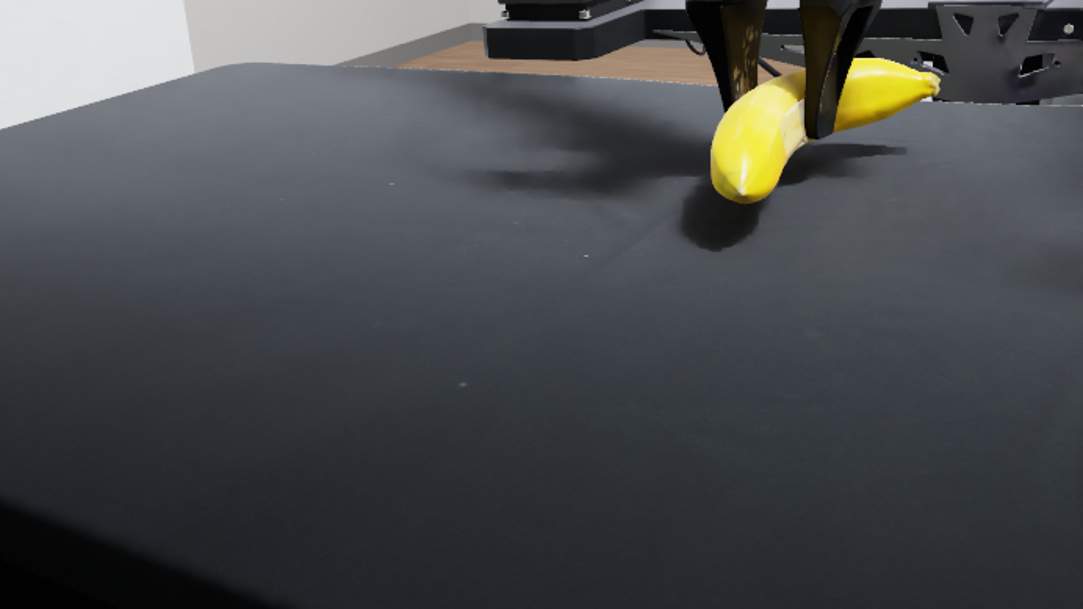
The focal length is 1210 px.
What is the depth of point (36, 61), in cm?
92.5
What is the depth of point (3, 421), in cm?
42.6
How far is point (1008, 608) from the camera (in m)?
0.286
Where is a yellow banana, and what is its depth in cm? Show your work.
Pixel: (753, 126)
Edges: (732, 106), (791, 154)
Apparent size = √((791 − 732)² + (154 − 106)²) = 76 px
Actual size ≈ 3.5 cm
Distance from the camera = focal length × actual size / apparent size = 1210 × 3.5 / 76 = 55.7 cm
